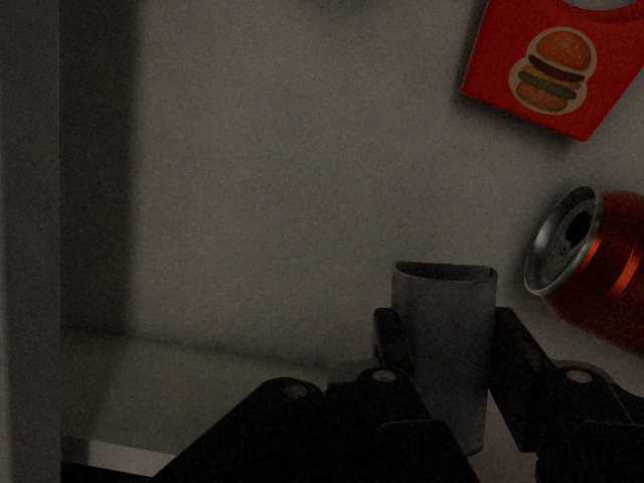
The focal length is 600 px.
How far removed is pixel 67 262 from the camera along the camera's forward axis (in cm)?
33.2

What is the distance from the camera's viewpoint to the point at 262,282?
323mm

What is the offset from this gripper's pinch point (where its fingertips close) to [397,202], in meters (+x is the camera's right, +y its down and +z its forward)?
(0.006, -0.047, 0.134)

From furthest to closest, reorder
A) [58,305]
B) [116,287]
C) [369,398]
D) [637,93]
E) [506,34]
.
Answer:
[116,287] → [637,93] → [506,34] → [58,305] → [369,398]

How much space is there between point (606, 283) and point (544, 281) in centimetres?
3.6

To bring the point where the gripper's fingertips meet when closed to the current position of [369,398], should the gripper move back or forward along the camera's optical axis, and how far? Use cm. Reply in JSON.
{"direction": "back", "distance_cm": 5.5}

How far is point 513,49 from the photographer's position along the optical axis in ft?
0.82

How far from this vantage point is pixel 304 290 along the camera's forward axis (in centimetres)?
32.2

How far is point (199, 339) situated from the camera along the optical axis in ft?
1.11

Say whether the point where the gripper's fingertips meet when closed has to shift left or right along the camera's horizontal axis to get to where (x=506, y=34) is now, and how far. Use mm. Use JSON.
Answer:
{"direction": "right", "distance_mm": 44}

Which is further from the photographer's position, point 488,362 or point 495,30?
point 495,30

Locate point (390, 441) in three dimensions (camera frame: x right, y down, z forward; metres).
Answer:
(0.011, 0.032, 0.094)

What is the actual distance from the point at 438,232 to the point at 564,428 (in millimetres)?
200

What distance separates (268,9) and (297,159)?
72 mm

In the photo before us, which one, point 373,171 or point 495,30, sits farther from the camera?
point 373,171

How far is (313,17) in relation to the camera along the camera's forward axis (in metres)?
0.28

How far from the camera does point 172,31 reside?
0.29 m

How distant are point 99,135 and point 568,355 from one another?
272 millimetres

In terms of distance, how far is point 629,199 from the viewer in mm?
248

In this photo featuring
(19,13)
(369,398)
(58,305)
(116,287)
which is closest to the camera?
(369,398)

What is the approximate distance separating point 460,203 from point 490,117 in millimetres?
44

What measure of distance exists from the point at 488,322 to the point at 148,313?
230mm

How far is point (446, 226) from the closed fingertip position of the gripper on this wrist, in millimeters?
143

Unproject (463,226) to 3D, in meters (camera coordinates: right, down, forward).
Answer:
(0.072, -0.007, 0.302)

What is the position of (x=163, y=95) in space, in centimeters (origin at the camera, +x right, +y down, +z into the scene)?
(-8.0, -7.4, 30.0)

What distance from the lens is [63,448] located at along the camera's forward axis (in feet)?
0.83

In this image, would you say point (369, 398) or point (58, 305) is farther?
point (58, 305)
